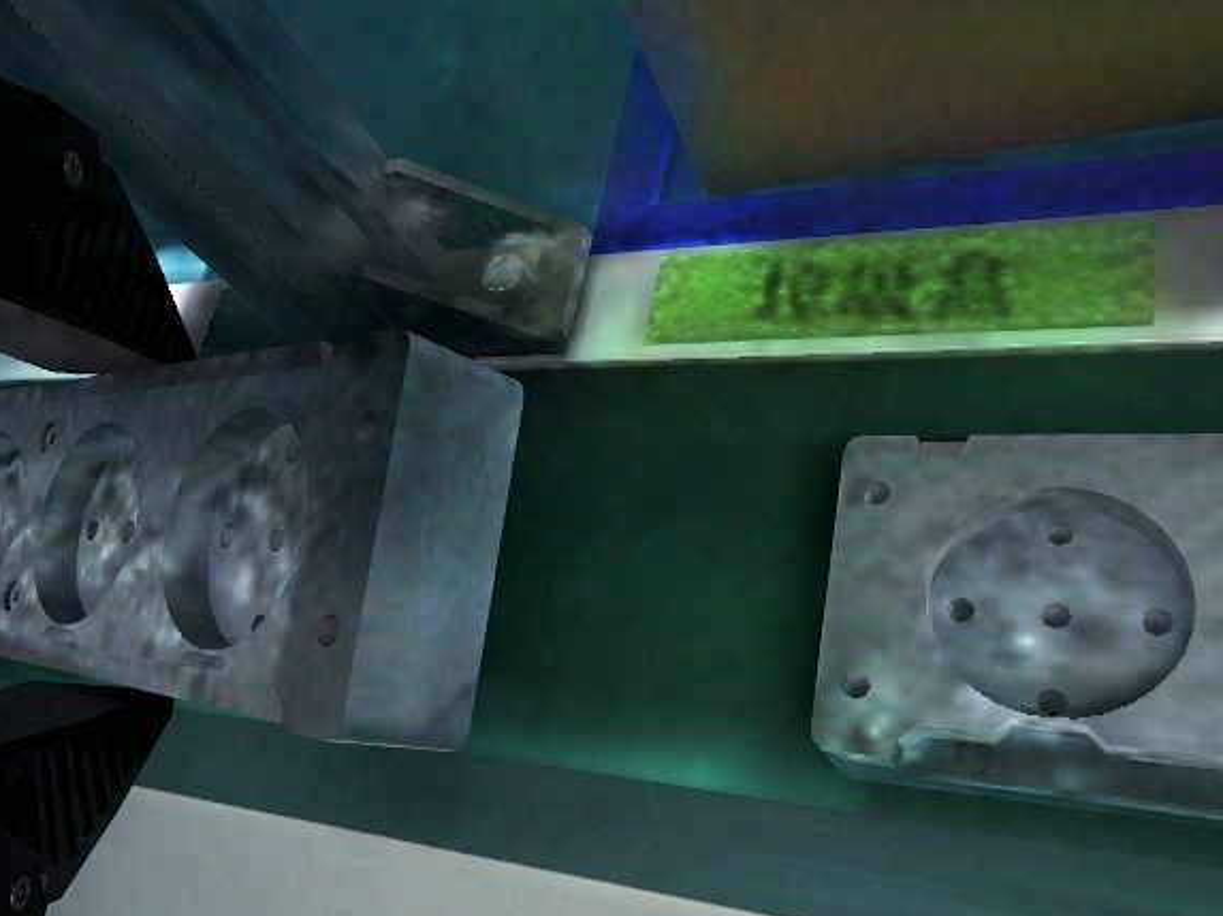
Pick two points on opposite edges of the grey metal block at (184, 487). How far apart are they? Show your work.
Actual size: about 5.5 cm
Edges: (151, 691), (205, 359)
Size in the image = sqrt((205 - 151)^2 + (691 - 359)^2) = 336 px
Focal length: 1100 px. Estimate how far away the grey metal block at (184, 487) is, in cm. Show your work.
Distance from the camera = focal length * actual size / size in the image = 1100 * 5.5 / 336 = 18.0 cm
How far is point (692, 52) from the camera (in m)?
0.214
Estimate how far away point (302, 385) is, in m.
0.157
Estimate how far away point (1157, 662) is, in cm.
16.3
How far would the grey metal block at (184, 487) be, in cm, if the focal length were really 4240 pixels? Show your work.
Distance from the camera = focal length * actual size / size in the image = 4240 * 5.5 / 336 = 69.4 cm
